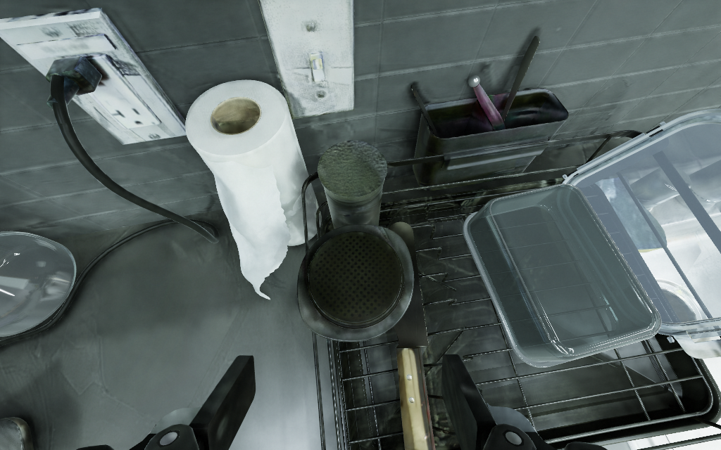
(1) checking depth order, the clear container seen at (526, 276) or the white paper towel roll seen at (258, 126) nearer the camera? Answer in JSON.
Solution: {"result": "white paper towel roll"}
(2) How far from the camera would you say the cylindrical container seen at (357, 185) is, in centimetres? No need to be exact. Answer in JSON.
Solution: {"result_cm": 22}
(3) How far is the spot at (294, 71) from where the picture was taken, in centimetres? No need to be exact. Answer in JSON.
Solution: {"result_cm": 24}
